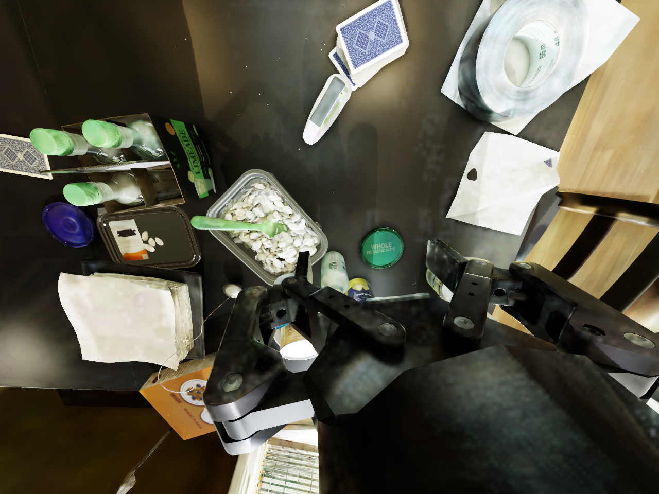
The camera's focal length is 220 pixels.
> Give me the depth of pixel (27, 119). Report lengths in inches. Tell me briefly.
Pixel (27, 119) lies at roughly 14.2 inches from the camera.
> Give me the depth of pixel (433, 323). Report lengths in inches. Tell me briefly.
Pixel (433, 323) lies at roughly 3.3 inches from the camera.
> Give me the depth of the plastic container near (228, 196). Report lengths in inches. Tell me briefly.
The plastic container near (228, 196) lies at roughly 13.9 inches from the camera.
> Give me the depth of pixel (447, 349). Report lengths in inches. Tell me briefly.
Pixel (447, 349) lies at roughly 2.8 inches from the camera.
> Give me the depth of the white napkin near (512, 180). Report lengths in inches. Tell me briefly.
The white napkin near (512, 180) lies at roughly 16.0 inches from the camera.
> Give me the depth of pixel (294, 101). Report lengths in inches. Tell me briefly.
Pixel (294, 101) lies at roughly 14.2 inches from the camera.
